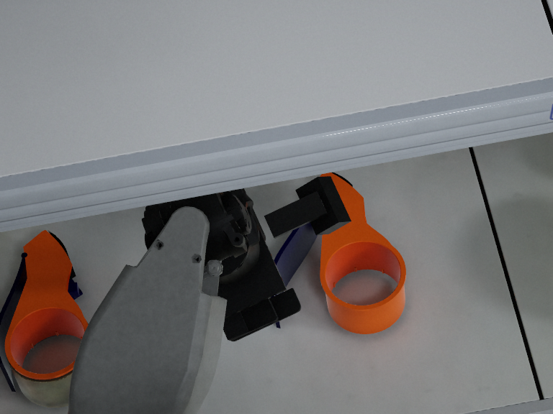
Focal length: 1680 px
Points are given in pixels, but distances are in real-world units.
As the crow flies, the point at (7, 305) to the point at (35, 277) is 0.04 metres.
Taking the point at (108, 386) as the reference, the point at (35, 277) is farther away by 0.38 metres.
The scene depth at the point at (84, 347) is 1.24 metres.
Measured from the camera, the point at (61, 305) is 1.59 metres away.
